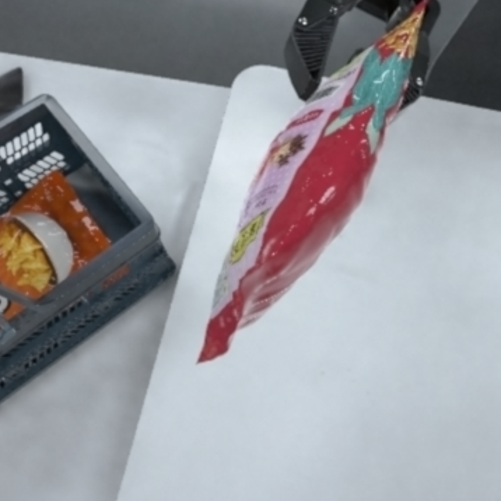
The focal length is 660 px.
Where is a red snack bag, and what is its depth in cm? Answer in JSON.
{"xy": [265, 244], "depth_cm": 33.4}
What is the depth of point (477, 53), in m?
1.476
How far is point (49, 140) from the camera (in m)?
0.764
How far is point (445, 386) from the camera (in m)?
0.747
